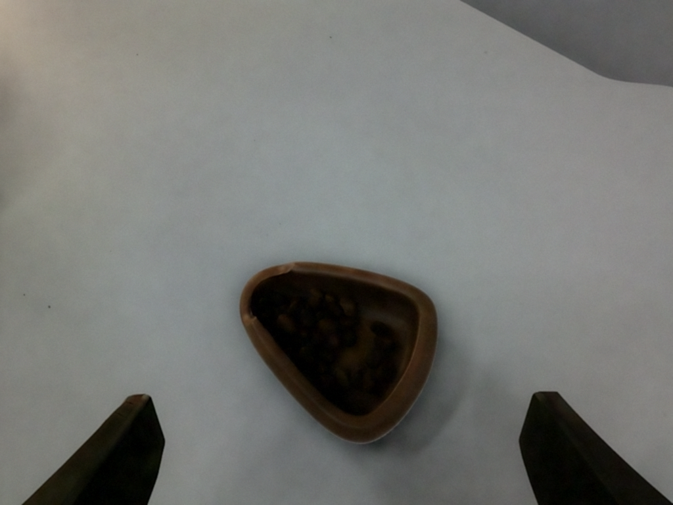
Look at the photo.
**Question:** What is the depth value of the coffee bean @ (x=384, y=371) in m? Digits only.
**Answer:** 0.196

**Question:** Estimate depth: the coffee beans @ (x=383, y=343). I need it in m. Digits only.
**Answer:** 0.204

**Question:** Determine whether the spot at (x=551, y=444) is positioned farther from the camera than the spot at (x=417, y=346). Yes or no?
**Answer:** no

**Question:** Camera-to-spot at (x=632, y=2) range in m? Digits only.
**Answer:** 0.292

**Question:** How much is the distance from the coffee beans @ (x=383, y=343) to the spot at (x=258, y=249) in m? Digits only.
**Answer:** 0.089

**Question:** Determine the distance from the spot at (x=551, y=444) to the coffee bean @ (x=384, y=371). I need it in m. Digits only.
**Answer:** 0.100

